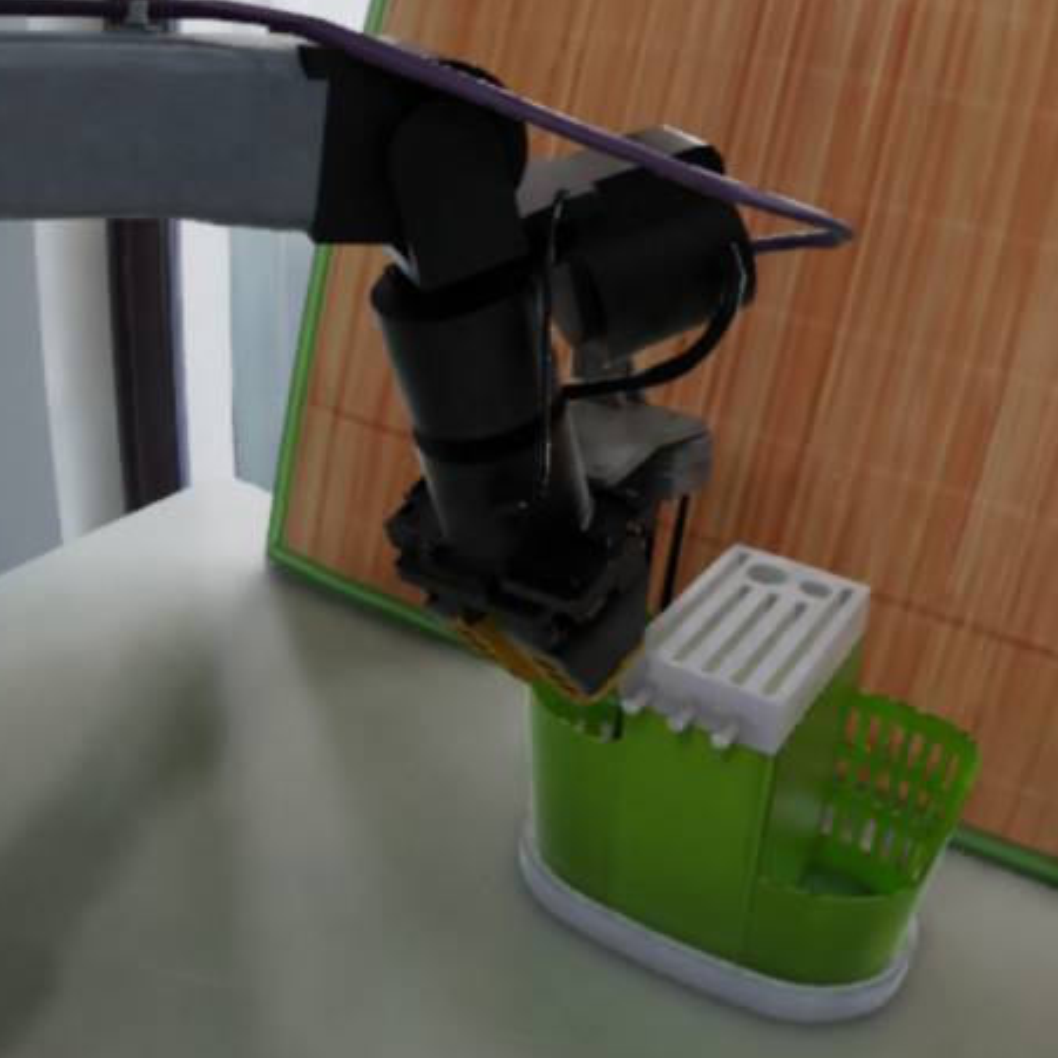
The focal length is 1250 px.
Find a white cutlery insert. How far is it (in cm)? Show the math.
Position in the image: (721, 655)
Edges: (661, 614), (827, 681)
Apparent span = √((827 − 661)² + (681 − 614)²) = 179 px
Real span ≈ 8.2 cm
Distance from the camera = focal length × real span ÷ apparent span = 1250 × 8.2 ÷ 179 = 57.3 cm
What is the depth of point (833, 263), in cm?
71.0
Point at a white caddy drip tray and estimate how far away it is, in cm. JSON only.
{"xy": [716, 979], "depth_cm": 59.7}
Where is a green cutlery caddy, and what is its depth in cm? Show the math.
Position in the image: (650, 859)
Edges: (539, 854), (970, 791)
Apparent span = √((970 − 539)² + (854 − 791)²) = 436 px
Real span ≈ 22.6 cm
Distance from the camera = focal length × real span ÷ apparent span = 1250 × 22.6 ÷ 436 = 64.8 cm
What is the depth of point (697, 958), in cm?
59.9
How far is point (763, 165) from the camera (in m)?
0.723
